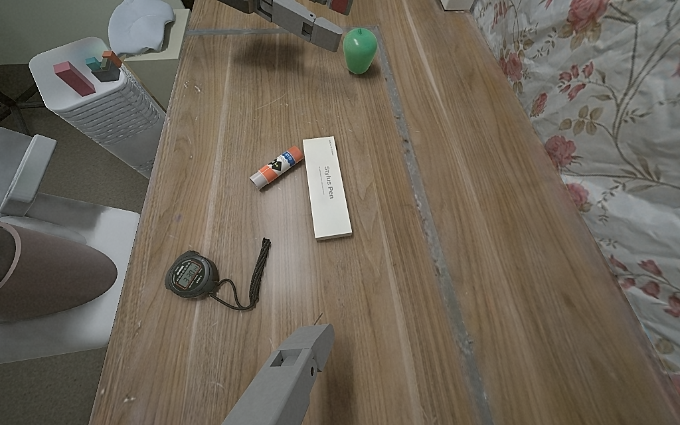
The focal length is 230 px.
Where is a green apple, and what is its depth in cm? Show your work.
Position in the image: (365, 42)
Opposite edges: (343, 51), (376, 51)
Apparent size = 376 - 343 = 33 px
Real size ≈ 6.7 cm
Distance = focal length · real size / apparent size = 230 · 6.7 / 33 = 46.7 cm
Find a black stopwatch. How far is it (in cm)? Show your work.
Position in the image: (196, 269)
Opposite edges: (172, 264), (214, 290)
Apparent size = √((214 - 172)² + (290 - 264)²) = 49 px
Real size ≈ 7.1 cm
Distance = focal length · real size / apparent size = 230 · 7.1 / 49 = 33.3 cm
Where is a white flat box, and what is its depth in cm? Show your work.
Position in the image: (330, 192)
Opposite edges: (308, 190), (343, 185)
Apparent size = √((343 - 308)² + (190 - 185)²) = 35 px
Real size ≈ 5.8 cm
Distance = focal length · real size / apparent size = 230 · 5.8 / 35 = 38.1 cm
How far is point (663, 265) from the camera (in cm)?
30.9
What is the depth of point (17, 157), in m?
0.448
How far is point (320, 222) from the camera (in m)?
0.364
